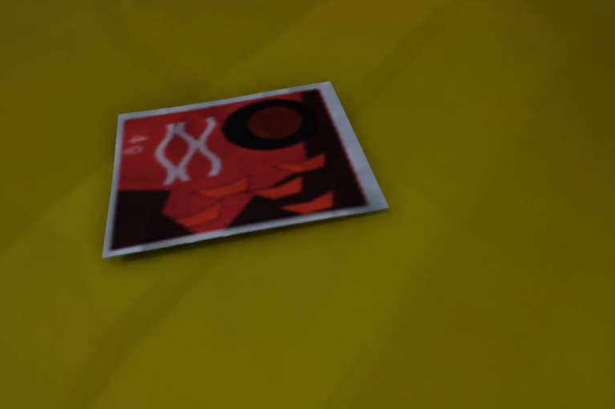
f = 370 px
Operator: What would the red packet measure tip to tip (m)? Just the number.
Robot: 0.065
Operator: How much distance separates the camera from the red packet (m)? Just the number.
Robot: 0.100
